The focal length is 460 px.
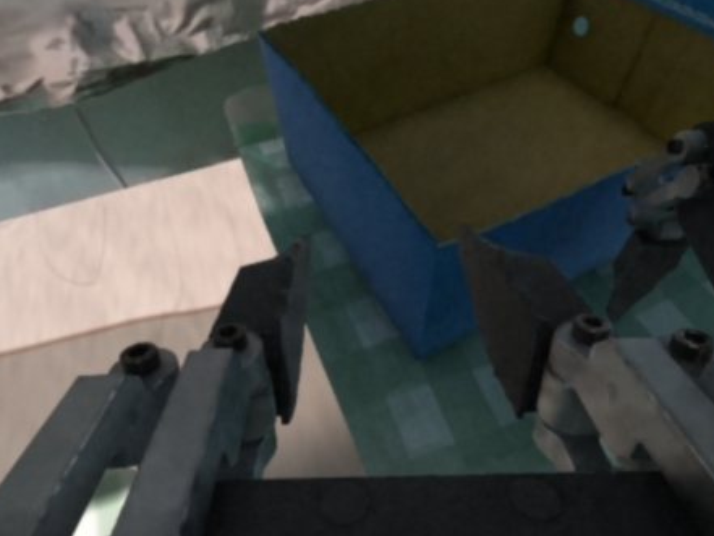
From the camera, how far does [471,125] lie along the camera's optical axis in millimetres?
446

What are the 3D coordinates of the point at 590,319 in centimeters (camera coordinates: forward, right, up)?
(7.3, 3.6, -0.8)

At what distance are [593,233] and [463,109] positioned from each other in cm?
22.5

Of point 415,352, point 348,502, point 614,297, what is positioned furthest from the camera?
point 415,352

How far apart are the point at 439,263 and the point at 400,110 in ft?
0.890

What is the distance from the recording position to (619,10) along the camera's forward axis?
41.2 centimetres

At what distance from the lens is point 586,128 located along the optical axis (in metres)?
0.438

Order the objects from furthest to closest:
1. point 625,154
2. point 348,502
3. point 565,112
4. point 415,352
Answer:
point 565,112
point 625,154
point 415,352
point 348,502

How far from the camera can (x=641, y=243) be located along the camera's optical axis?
7.89 inches

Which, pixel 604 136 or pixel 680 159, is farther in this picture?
pixel 604 136

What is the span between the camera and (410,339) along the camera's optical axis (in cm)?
29.6

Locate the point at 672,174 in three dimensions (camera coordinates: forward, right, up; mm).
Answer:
(276, 185, 55)

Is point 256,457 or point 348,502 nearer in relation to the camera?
point 348,502

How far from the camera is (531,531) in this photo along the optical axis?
0.044 m

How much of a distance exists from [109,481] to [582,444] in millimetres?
582

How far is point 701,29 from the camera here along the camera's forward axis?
361 millimetres

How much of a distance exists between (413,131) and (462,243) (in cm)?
33.9

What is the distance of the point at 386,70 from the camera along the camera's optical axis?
1.342 ft

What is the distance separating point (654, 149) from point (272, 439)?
1.501 feet

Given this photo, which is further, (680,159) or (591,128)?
(591,128)

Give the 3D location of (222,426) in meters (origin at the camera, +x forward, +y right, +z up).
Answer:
(0.054, -0.016, -0.019)

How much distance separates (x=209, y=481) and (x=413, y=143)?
0.414m

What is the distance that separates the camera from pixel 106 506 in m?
0.500
